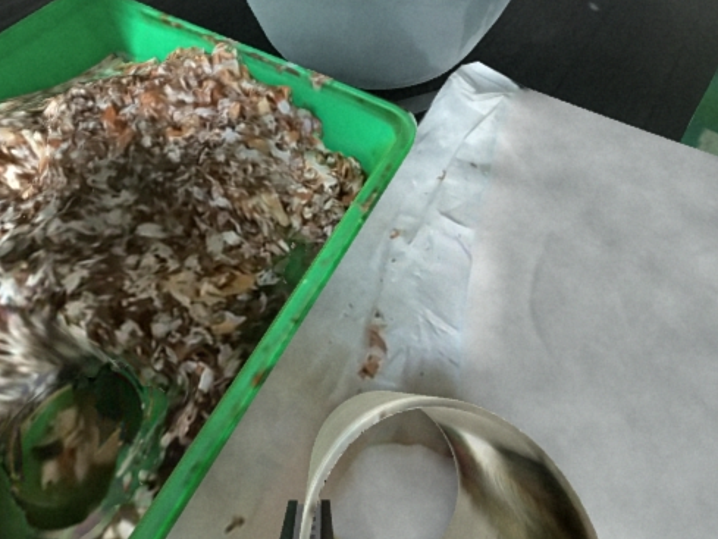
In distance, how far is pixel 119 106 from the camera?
18.4 cm

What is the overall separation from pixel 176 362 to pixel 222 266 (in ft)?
0.240

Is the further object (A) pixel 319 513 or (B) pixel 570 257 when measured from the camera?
(B) pixel 570 257

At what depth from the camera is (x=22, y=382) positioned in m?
0.151

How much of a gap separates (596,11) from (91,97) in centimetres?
58.8

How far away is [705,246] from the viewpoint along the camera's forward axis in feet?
0.931

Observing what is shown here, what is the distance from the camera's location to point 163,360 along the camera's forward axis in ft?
0.531

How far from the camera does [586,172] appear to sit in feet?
0.996

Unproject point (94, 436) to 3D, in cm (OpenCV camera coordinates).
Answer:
(-18.0, 11.4, 15.3)

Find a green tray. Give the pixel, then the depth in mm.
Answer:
(24, 55), 224 mm

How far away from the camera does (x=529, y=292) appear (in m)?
0.241

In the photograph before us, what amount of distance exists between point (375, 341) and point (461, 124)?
24.2 centimetres

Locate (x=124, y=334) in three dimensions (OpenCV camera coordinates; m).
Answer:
(-0.150, 0.041, 0.150)

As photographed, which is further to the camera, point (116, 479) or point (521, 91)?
point (521, 91)

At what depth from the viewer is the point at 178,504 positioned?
0.105m

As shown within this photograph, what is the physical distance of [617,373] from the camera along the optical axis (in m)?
0.224

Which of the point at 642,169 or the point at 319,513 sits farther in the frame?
the point at 642,169

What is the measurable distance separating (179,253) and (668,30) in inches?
24.69
